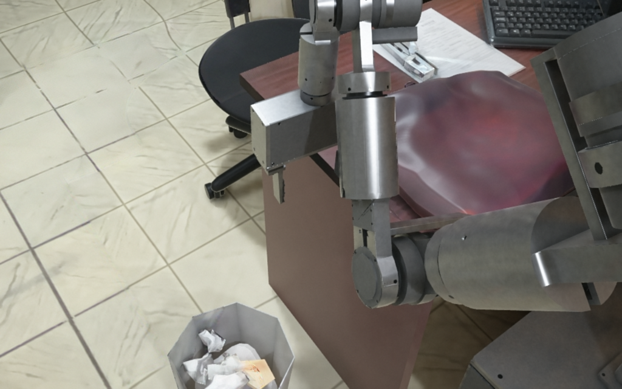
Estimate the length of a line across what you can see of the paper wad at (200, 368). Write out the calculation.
True span ≈ 5.5 cm
Opposite edges: (197, 358), (205, 380)
Span in pixels = sqrt((205 - 197)^2 + (380 - 358)^2) = 23 px
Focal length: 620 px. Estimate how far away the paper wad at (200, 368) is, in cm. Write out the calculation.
Depth = focal length * true span / span in pixels = 620 * 5.5 / 23 = 148.3 cm
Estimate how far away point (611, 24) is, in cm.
38.1
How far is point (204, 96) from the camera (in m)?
2.392
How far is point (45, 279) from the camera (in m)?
1.820
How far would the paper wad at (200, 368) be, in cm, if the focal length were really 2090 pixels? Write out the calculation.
Depth = focal length * true span / span in pixels = 2090 * 5.5 / 23 = 499.8 cm
